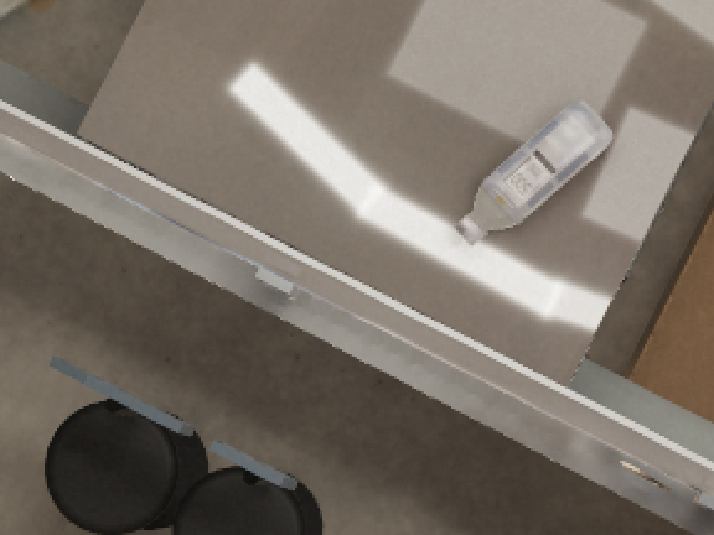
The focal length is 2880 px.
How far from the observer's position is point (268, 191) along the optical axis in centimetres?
323.3

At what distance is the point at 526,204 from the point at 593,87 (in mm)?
167

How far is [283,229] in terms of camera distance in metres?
3.230

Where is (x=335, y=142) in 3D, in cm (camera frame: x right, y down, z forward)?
(-2.4, -14.1, 323.5)

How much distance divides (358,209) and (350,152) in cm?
6.5

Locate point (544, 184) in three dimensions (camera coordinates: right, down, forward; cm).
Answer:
(20.6, -9.1, 316.4)

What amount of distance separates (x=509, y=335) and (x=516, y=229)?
0.120 metres

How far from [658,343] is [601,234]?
75.3cm

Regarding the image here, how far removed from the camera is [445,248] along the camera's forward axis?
126.82 inches

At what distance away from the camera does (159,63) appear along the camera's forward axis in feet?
10.659

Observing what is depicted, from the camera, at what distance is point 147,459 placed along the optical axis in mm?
3616

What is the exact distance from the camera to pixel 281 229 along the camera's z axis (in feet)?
10.596

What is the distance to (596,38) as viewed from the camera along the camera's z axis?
3233mm

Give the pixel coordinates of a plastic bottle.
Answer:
(502, 201)

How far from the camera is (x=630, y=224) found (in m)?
3.216
